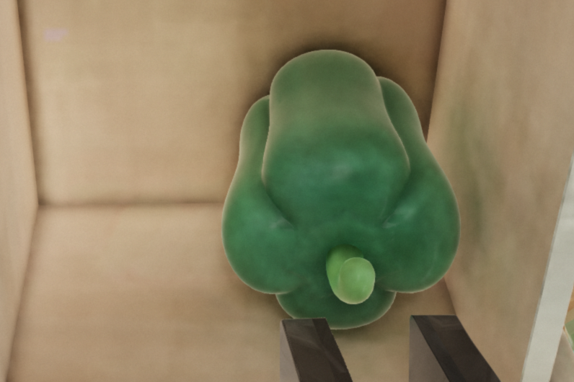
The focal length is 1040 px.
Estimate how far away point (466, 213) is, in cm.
23.1
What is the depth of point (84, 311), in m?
0.244
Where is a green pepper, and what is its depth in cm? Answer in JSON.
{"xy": [339, 232], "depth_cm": 21.2}
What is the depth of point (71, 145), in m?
0.269
